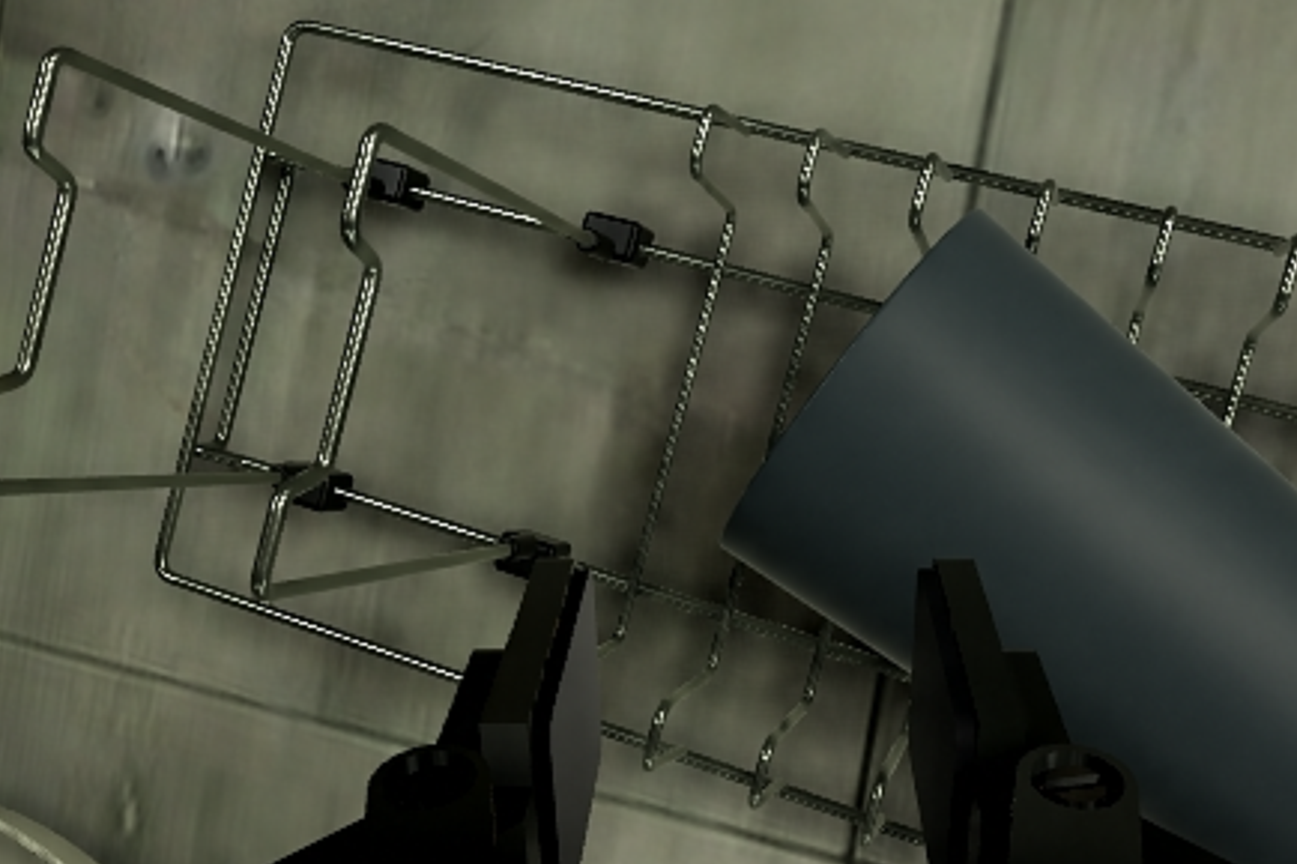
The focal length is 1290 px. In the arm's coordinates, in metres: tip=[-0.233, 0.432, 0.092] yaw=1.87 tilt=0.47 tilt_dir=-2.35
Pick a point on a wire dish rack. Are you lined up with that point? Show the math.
Wire dish rack: pixel (330, 491)
Spot straight below the gripper: (844, 596)
Offset right in the picture ≈ -0.154 m
Offset up in the picture ≈ 0.019 m
Picture right, in the arm's axes = (cos(yaw), sin(yaw)) = (cos(1.87), sin(1.87)) = (-0.295, 0.956)
Picture up, in the arm's axes = (-sin(yaw), cos(yaw)) = (-0.956, -0.295)
Move = offset right × picture right + offset up × picture up = -0.154 × (-0.295, 0.956) + 0.019 × (-0.956, -0.295) = (0.027, -0.153) m
Goal = tip + move = (-0.233, 0.432) + (0.027, -0.153) = (-0.206, 0.279) m
Distance to move = √(0.027² + (-0.153)²) = 0.155 m
Lined up (within 0.02 m)? 0.155 ≥ 0.02, so no
